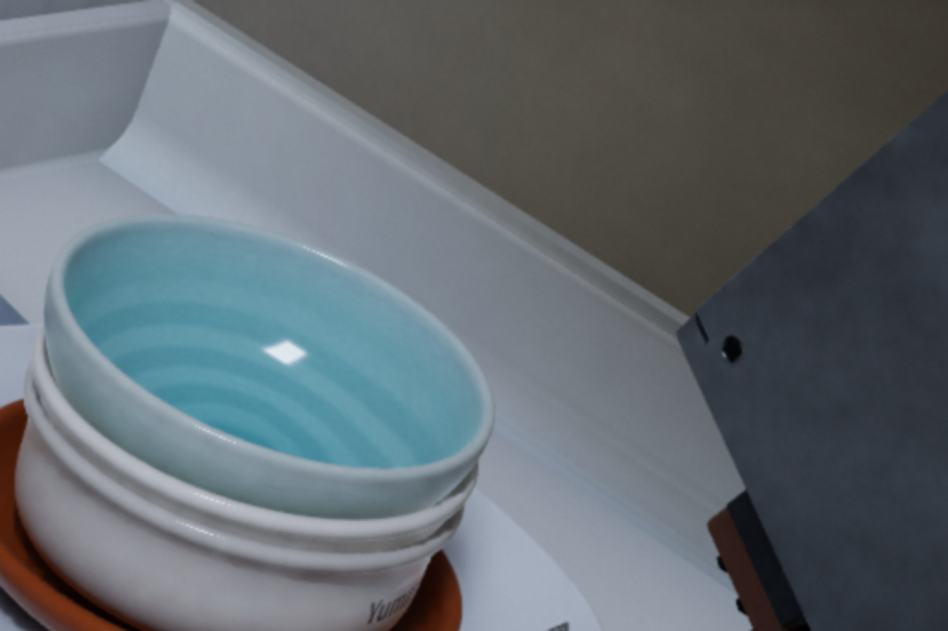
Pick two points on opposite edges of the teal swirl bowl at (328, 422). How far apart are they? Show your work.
Real span: about 11.6 cm
Edges: (44, 295), (486, 443)
Span in the image = sqrt((486 - 44)^2 + (443 - 295)^2) = 466 px
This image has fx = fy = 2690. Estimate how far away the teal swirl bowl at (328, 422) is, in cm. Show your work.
Depth = focal length * real span / span in the image = 2690 * 11.6 / 466 = 67.0 cm
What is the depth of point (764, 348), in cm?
43.5
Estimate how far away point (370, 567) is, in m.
0.659
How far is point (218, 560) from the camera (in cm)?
65.1
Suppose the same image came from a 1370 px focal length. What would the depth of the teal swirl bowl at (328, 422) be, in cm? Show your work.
Depth = focal length * real span / span in the image = 1370 * 11.6 / 466 = 34.1 cm
